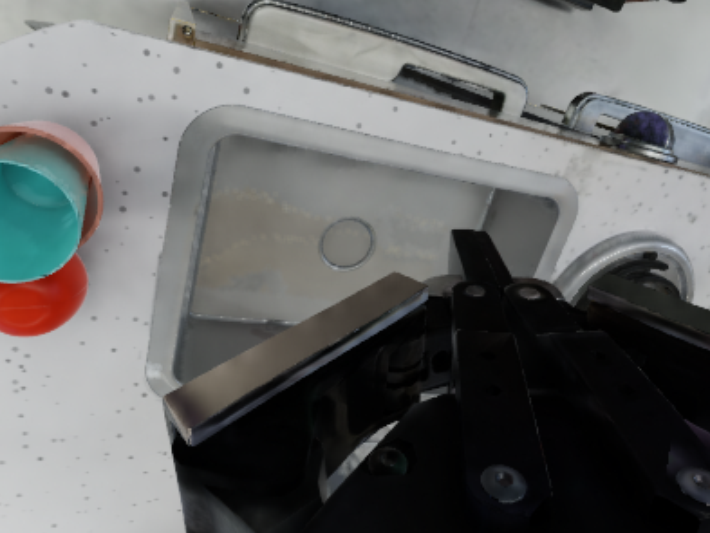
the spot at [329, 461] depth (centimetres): 11
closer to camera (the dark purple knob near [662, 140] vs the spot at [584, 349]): spot at [584, 349]
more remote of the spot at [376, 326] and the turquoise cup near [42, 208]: turquoise cup near [42, 208]
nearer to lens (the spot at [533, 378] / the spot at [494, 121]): spot at [533, 378]
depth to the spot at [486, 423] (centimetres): 8
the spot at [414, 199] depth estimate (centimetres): 39
